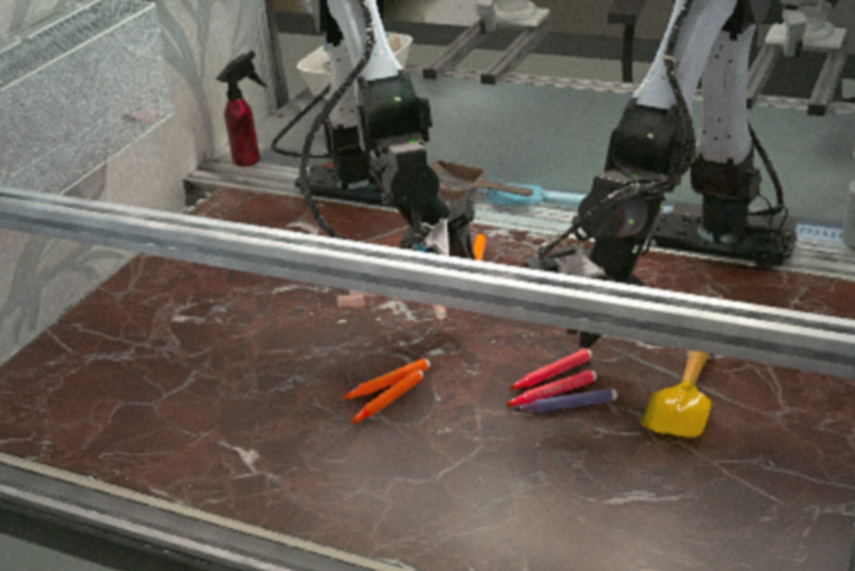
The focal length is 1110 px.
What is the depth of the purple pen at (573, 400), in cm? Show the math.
Real size ≈ 12.5 cm
Edges: (514, 409), (616, 394)
Size in the image = √((616 - 514)² + (409 - 394)²) = 103 px
Distance = focal length × real size / size in the image = 1110 × 12.5 / 103 = 134.7 cm
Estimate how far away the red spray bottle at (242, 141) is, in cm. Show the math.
Real size ≈ 11.7 cm
Edges: (235, 101), (247, 166)
Size in the image = √((247 - 235)² + (166 - 101)²) = 66 px
Distance = focal length × real size / size in the image = 1110 × 11.7 / 66 = 196.8 cm
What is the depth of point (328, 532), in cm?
120.1
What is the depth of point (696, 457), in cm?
125.4
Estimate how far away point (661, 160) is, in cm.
126.0
